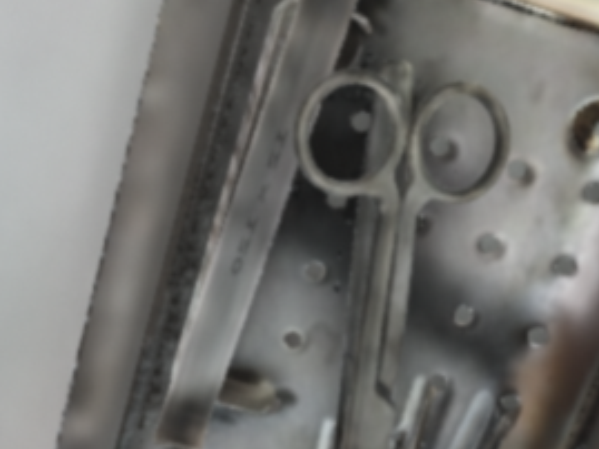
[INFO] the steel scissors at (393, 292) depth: 6.5 inches.
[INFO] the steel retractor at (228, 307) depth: 6.7 inches.
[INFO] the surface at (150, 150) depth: 5.0 inches.
